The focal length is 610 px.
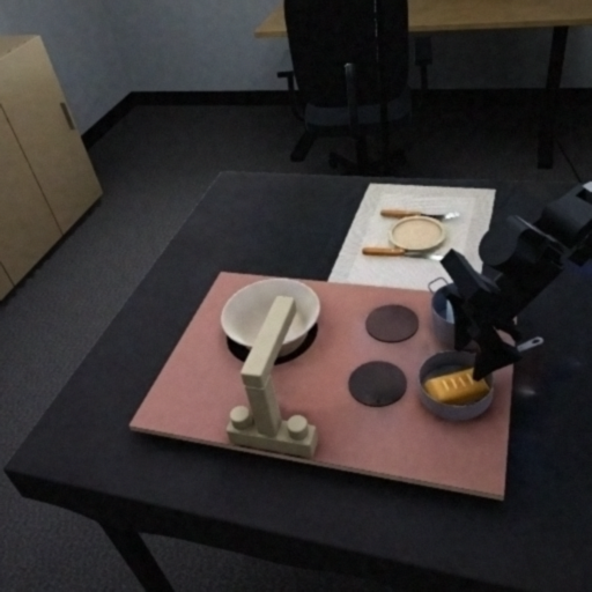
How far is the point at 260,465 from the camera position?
984mm

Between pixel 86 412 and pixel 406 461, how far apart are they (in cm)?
59.5

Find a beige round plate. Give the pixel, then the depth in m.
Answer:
(417, 231), 1.382 m

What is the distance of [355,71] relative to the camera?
242.4 cm

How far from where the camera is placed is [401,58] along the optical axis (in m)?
2.363

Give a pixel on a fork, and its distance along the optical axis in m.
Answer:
[405,215], 1.436 m

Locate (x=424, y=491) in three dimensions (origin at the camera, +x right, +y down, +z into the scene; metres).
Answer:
(0.193, 0.294, 0.910)

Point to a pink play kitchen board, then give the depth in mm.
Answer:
[327,394], 1021 mm

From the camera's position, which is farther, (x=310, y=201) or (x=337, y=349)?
(x=310, y=201)

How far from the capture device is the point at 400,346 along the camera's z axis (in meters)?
1.081

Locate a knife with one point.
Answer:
[378,250]

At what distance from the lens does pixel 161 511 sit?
0.963m

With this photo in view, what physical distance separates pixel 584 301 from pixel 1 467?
190.5 centimetres

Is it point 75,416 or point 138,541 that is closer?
point 75,416

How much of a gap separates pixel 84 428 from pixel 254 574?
0.840 meters

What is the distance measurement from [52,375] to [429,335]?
1.785 metres

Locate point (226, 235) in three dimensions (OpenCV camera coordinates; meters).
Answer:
(-0.173, -0.150, 1.495)

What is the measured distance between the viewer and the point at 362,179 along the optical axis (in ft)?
5.256

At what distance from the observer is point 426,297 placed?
1.167 metres

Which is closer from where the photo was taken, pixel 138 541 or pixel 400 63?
pixel 138 541

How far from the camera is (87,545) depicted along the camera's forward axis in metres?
1.820
